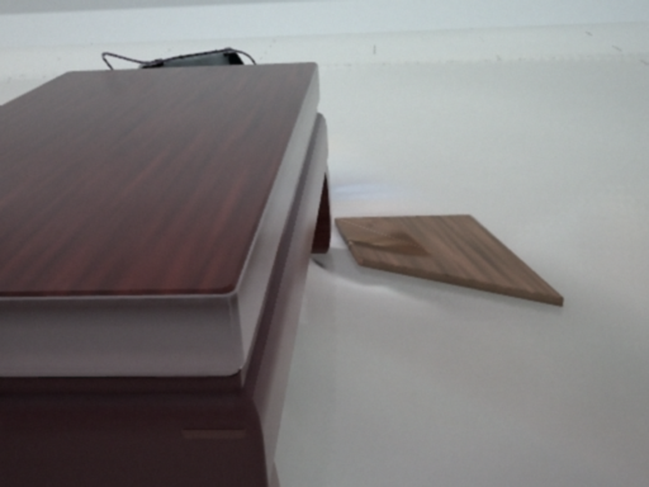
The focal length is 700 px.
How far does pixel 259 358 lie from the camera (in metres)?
0.779

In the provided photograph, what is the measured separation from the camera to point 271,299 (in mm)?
896

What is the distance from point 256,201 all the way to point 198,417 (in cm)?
28.1

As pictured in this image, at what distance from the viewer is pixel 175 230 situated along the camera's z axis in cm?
79.6

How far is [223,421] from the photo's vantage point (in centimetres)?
70.8

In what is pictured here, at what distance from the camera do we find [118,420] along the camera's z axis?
716 mm

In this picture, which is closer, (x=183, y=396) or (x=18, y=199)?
(x=183, y=396)

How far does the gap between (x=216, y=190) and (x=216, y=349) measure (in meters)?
0.284

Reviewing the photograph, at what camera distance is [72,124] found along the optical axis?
1258 millimetres

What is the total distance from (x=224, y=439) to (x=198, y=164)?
1.449 feet

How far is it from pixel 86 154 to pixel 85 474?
1.731 feet

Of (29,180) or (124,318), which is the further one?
(29,180)

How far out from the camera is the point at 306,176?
1330mm

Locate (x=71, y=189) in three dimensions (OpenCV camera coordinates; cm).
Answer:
(-33.9, -7.2, 93.9)

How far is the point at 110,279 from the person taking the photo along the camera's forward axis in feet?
2.263

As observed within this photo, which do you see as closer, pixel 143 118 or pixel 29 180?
pixel 29 180

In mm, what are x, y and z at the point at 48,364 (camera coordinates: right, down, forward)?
(-276, 121, 703)
